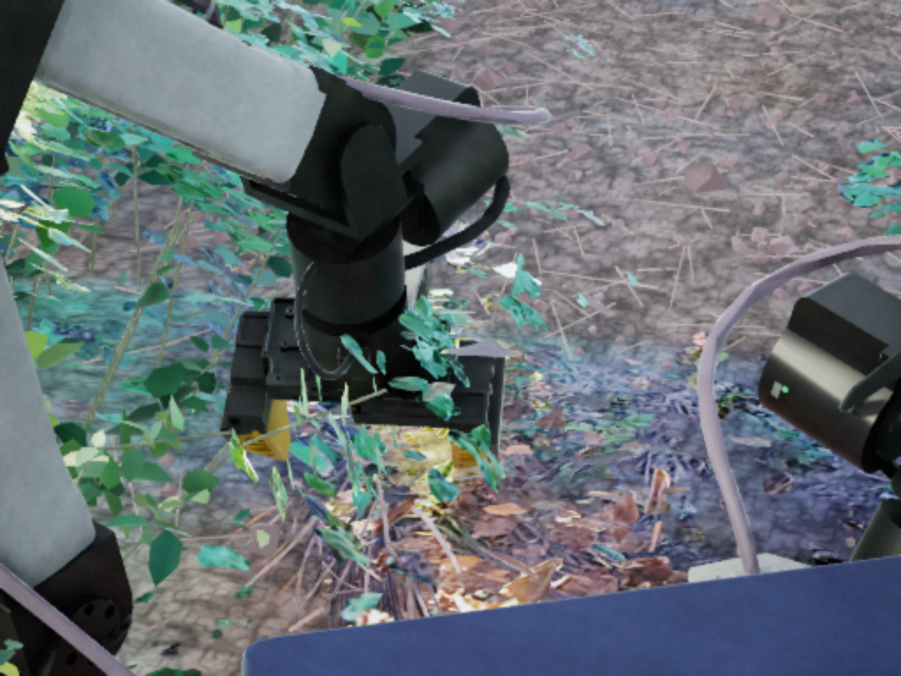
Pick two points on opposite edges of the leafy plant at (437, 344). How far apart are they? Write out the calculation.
Actual span ≈ 2.0 cm
Opposite edges: (415, 355), (450, 338)
Span in pixels = √((450 - 415)² + (355 - 338)²) = 39 px
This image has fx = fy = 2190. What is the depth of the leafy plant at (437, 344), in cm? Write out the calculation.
Depth = focal length × actual span / span in pixels = 2190 × 2.0 / 39 = 112.3 cm
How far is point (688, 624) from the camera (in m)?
0.79
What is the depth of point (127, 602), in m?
1.01
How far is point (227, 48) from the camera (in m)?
0.96
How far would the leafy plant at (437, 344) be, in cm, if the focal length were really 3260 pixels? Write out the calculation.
Depth = focal length × actual span / span in pixels = 3260 × 2.0 / 39 = 167.2 cm
